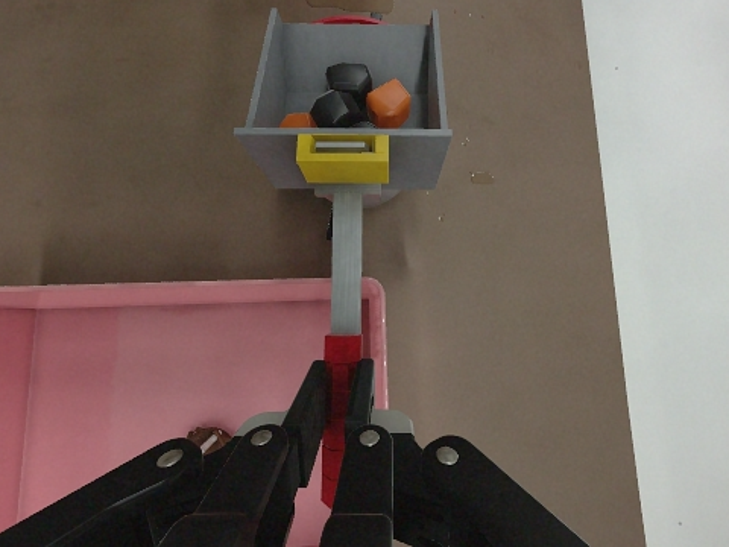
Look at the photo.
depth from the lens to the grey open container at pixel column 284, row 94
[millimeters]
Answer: 161
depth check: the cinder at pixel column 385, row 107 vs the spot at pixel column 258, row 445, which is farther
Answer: cinder at pixel column 385, row 107
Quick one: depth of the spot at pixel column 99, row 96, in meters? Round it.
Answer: 0.33
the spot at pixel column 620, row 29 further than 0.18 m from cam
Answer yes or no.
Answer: yes
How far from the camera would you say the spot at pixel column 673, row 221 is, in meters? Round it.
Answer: 0.29
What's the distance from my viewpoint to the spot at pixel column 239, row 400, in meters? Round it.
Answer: 0.28
